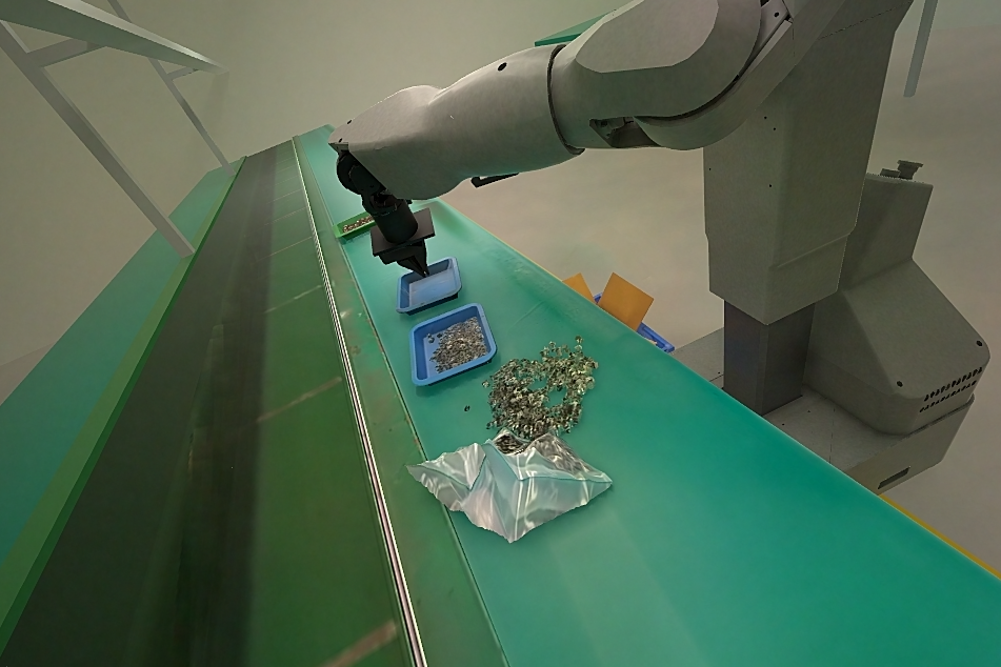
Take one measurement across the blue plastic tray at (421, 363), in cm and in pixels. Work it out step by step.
Real span ≈ 11.8 cm
Opposite edges: (410, 360), (490, 329)
Span in the image = √((490 - 410)² + (360 - 329)²) = 86 px
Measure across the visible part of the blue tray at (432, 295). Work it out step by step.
Real span ≈ 11.8 cm
Opposite edges: (396, 298), (459, 274)
Span in the image = √((459 - 396)² + (298 - 274)²) = 67 px
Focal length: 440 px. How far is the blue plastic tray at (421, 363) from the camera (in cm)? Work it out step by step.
Depth = focal length × real span / span in the image = 440 × 11.8 / 86 = 60.4 cm
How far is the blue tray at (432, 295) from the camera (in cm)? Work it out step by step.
Depth = focal length × real span / span in the image = 440 × 11.8 / 67 = 77.5 cm
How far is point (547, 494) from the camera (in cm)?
36.9
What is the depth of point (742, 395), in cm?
99.7
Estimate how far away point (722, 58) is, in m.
0.32
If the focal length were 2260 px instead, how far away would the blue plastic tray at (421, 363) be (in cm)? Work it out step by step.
Depth = focal length × real span / span in the image = 2260 × 11.8 / 86 = 310.1 cm
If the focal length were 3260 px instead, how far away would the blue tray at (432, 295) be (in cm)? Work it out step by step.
Depth = focal length × real span / span in the image = 3260 × 11.8 / 67 = 574.1 cm
